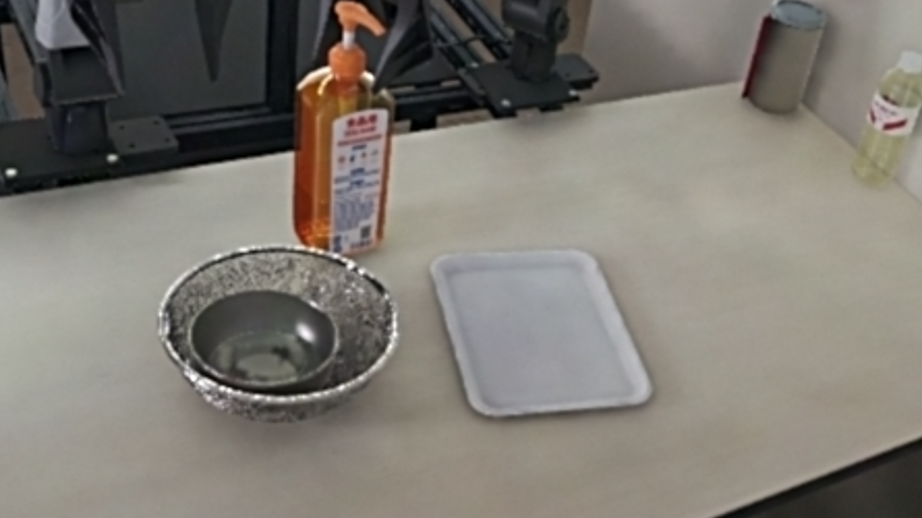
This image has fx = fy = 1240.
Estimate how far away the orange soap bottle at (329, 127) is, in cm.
127.8
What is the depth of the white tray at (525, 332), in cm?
137.5
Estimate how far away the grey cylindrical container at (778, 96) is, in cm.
178.5
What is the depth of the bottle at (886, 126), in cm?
173.1
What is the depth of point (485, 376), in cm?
126.2
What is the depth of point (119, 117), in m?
1.501
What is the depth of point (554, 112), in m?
1.709
